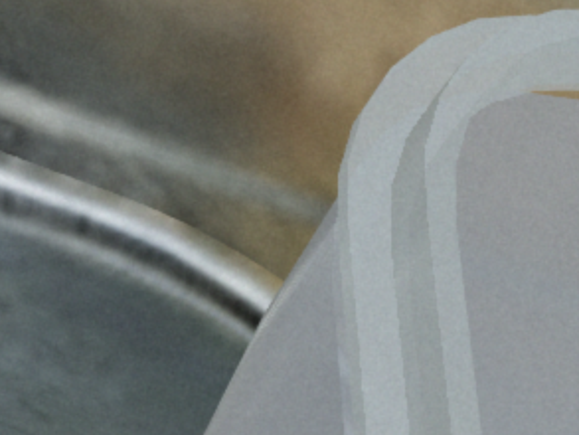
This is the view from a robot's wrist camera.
Prompt: What's the distance between the point at (x=230, y=196) and the point at (x=127, y=165)?
A) 3.3 centimetres
B) 1.8 centimetres
Response: B

Prompt: Give me the range from the camera to the point at (x=80, y=95).
A) 25.7 centimetres
B) 43.0 centimetres
C) 72.0 centimetres
D) 15.4 centimetres
Response: A

Prompt: what is distance of the point at (x=18, y=121) to the camera
A) 13.3 centimetres
B) 25.3 centimetres
Response: B

Prompt: Find the depth of the point at (x=259, y=256).
A) 41.8 centimetres
B) 25.6 centimetres
C) 15.7 centimetres
D) 9.6 centimetres
Response: B

Prompt: I'm wondering how far the point at (x=18, y=121) is from the point at (x=259, y=256).
A) 4.6 centimetres
B) 2.4 centimetres
Response: A

Prompt: What distance separates the point at (x=127, y=165) from the camera?
A) 25.6 centimetres
B) 49.4 centimetres
Response: A

Prompt: What is the distance between the camera and the point at (x=230, y=196)?
A) 26.0 centimetres
B) 15.6 centimetres
Response: A

